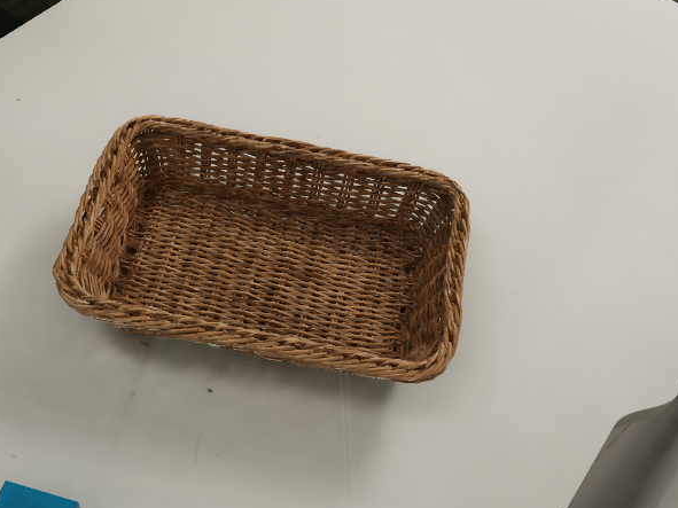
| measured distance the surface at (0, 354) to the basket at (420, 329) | 319 mm |
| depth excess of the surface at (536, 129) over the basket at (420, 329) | 183 mm |
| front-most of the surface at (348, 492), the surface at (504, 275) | the surface at (348, 492) |
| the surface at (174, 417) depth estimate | 626 mm |
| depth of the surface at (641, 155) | 841 mm |
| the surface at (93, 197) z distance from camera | 649 mm |
